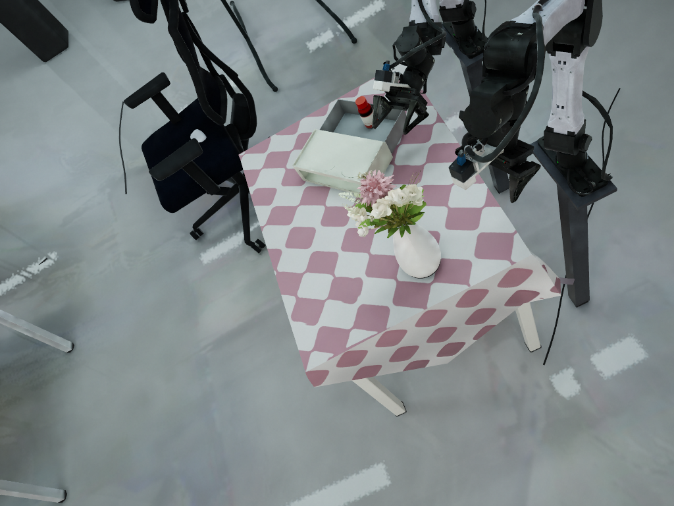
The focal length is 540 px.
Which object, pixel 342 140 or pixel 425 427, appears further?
pixel 425 427

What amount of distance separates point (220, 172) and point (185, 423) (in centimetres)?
106.8

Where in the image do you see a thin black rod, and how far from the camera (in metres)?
(273, 85), 3.133 metres

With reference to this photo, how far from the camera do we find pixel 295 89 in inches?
121.46

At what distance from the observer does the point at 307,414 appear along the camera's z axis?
210.3 cm

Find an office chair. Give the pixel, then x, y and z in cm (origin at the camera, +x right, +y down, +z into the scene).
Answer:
[168, 161], at (-64.6, -35.0, 208.1)

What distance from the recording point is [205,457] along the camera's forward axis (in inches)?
86.11

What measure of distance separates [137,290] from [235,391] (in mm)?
887

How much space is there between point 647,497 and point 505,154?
125.8cm

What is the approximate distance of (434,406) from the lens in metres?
1.929

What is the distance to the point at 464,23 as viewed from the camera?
5.117ft

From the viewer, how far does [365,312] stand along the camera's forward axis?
1.326 m

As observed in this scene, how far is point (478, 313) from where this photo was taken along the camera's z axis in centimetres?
135.3

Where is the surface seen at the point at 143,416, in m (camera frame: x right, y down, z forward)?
(-0.857, 0.722, 2.403)

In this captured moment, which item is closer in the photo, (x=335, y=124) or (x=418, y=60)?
(x=418, y=60)

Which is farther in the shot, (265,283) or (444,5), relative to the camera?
(265,283)

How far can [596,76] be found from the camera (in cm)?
233.6

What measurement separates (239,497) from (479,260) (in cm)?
138.3

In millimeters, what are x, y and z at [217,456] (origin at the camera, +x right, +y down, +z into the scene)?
(-478, 812, 2168)
